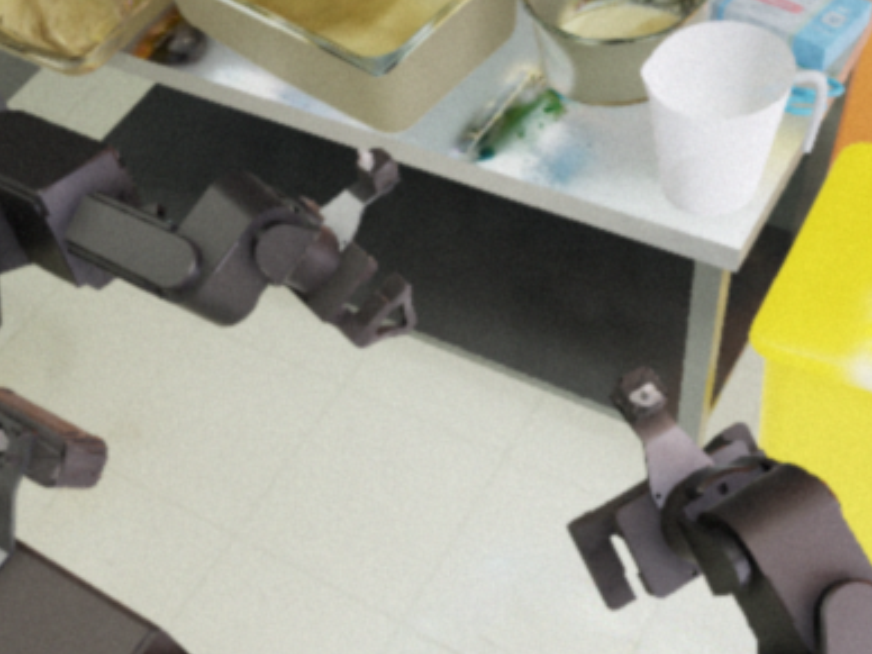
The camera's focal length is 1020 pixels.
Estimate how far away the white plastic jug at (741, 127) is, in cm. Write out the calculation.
True size ≈ 19.2 cm
Edge pixels: (723, 20), (754, 195)
Size in pixels = √((754 − 723)² + (195 − 20)²) = 178 px
Distance from the camera = focal length × true size / size in pixels = 1020 × 19.2 / 178 = 110.0 cm
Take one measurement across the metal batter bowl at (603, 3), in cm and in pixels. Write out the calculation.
True size ≈ 21.1 cm
Edge pixels: (530, 20), (707, 7)
Size in pixels = √((707 − 530)² + (20 − 7)²) = 177 px
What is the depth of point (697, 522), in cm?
59.1
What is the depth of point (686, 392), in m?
1.572
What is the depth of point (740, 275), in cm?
191.7
